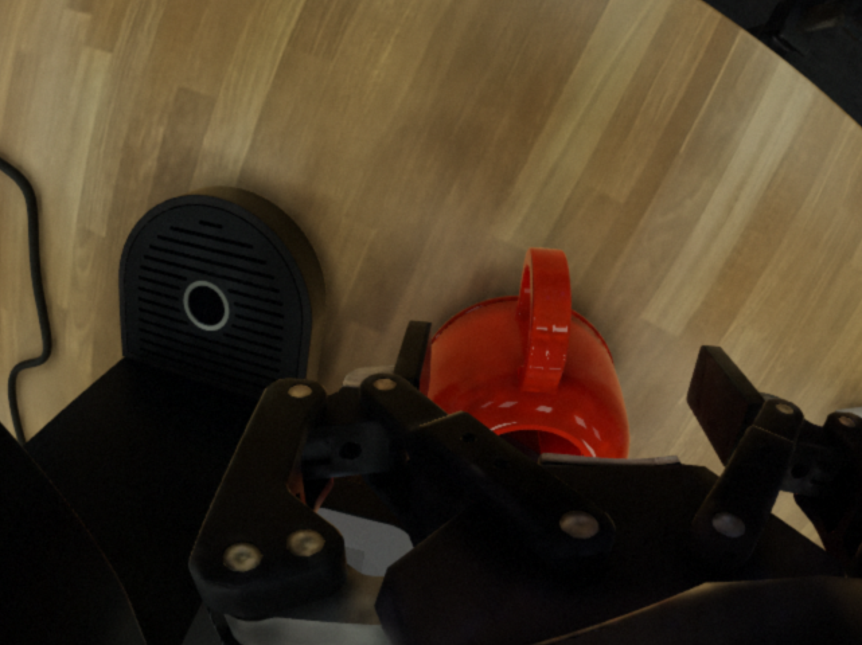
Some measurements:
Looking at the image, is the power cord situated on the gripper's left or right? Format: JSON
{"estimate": "left"}
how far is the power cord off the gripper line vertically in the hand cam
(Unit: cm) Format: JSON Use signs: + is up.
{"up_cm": -6}
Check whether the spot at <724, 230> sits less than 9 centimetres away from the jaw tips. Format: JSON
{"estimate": false}
